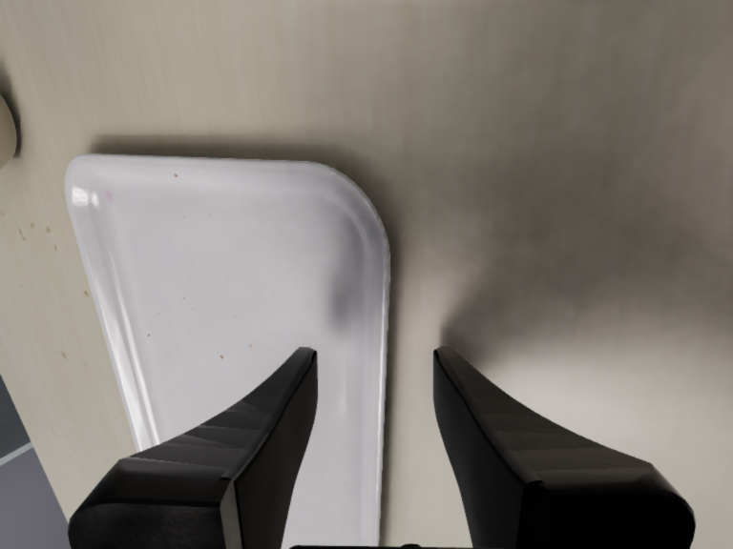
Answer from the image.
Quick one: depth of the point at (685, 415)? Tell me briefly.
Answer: From the lens, the point at (685, 415) is about 96 millimetres away.
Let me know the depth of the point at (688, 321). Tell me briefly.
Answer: The point at (688, 321) is at a depth of 89 millimetres.
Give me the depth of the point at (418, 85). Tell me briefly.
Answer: In this image, the depth of the point at (418, 85) is roughly 102 millimetres.
